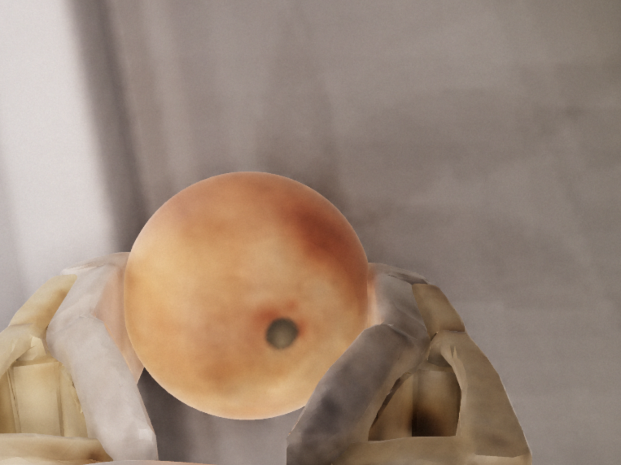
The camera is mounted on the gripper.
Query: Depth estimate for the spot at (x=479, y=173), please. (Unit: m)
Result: 0.241 metres
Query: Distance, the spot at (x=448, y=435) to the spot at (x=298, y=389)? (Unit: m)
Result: 0.034 metres
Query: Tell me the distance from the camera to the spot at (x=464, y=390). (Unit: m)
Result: 0.135 metres
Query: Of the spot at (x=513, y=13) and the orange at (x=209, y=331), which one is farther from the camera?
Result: the spot at (x=513, y=13)
